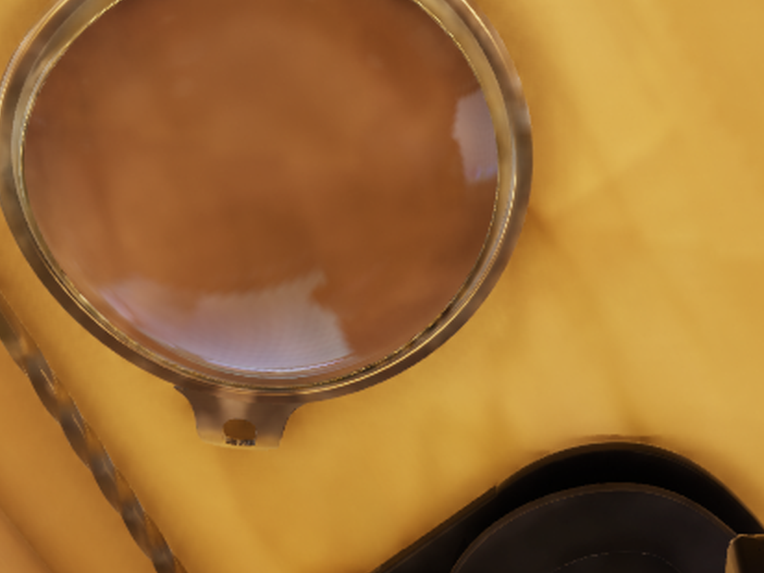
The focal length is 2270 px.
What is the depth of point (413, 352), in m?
0.335
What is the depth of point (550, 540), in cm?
34.7
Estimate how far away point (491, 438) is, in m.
0.355
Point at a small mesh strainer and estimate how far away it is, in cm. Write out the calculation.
Position in the image: (393, 154)
Edges: (2, 212), (527, 212)
Size in the image = 527 - 2 = 525 px
True size ≈ 7.5 cm
Depth = focal length * true size / size in the image = 2270 * 7.5 / 525 = 32.4 cm
